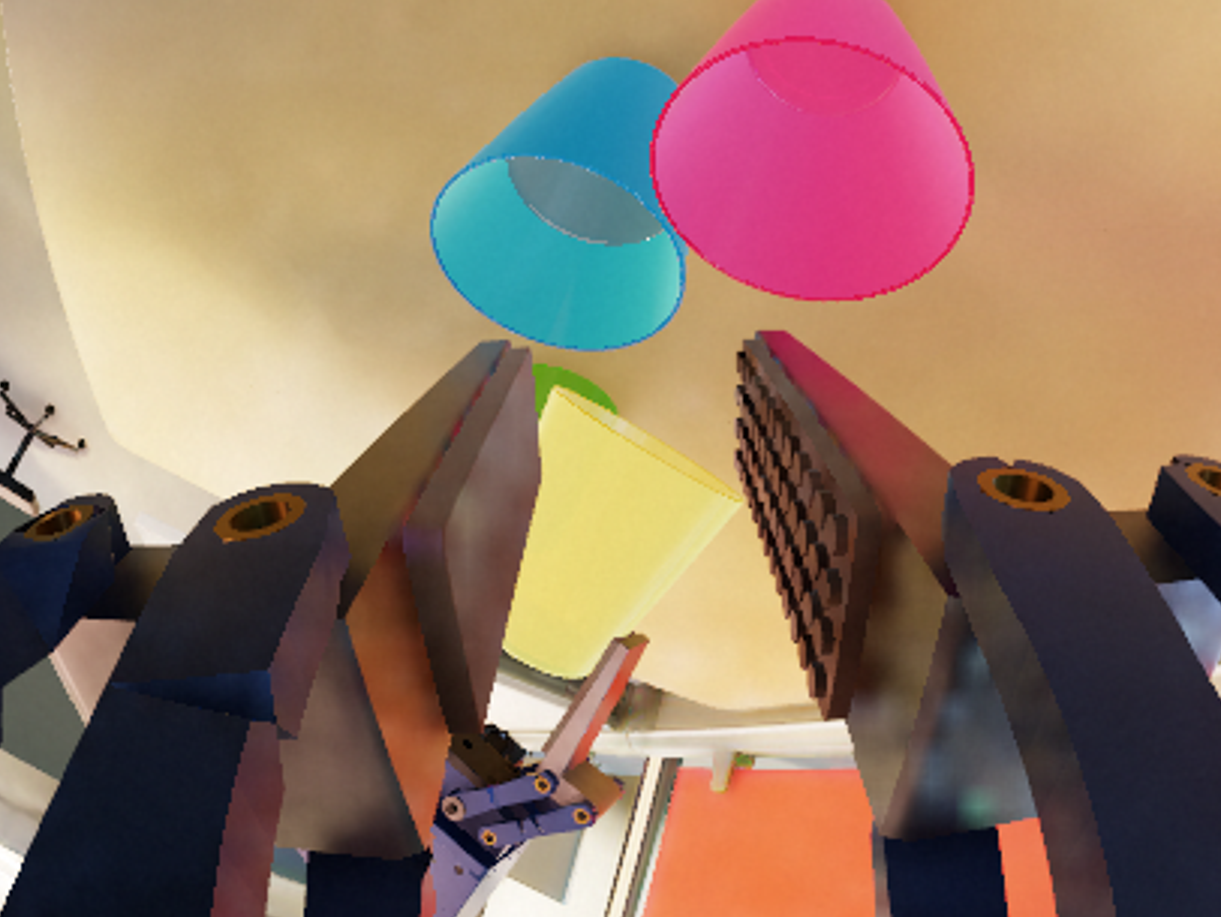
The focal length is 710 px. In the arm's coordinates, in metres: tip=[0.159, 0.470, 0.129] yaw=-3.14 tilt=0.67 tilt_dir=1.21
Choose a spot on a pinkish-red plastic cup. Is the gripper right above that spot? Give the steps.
Pinkish-red plastic cup: pixel (813, 145)
Where the gripper would land: (761, 3)
Error right in the picture ≈ 0.022 m
Error up in the picture ≈ -0.047 m
Picture right, in the arm's axes = (cos(yaw), sin(yaw)) = (cos(-3.14), sin(-3.14)) = (-1.000, -0.002)
Picture up, in the arm's axes = (-sin(yaw), cos(yaw)) = (0.002, -1.000)
Move = error right × picture right + error up × picture up = 0.022 × (-1.000, -0.002) + (-0.047) × (0.002, -1.000) = (-0.022, 0.047) m
New position = tip + move = (0.159, 0.470) + (-0.022, 0.047) = (0.137, 0.517) m
Distance to move = √((-0.022)² + 0.047²) = 0.052 m
Lined up (within 0.02 m)? 0.052 ≥ 0.02, so no
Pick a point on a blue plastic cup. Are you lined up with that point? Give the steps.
Blue plastic cup: pixel (551, 202)
Where the gripper would land: (761, 3)
Error right in the picture ≈ -0.063 m
Error up in the picture ≈ -0.074 m
Picture right, in the arm's axes = (cos(yaw), sin(yaw)) = (cos(-3.14), sin(-3.14)) = (-1.000, -0.002)
Picture up, in the arm's axes = (-sin(yaw), cos(yaw)) = (0.002, -1.000)
Move = error right × picture right + error up × picture up = -0.063 × (-1.000, -0.002) + (-0.074) × (0.002, -1.000) = (0.063, 0.074) m
New position = tip + move = (0.159, 0.470) + (0.063, 0.074) = (0.222, 0.544) m
Distance to move = √(0.063² + 0.074²) = 0.097 m
Lined up (within 0.02 m)? 0.097 ≥ 0.02, so no
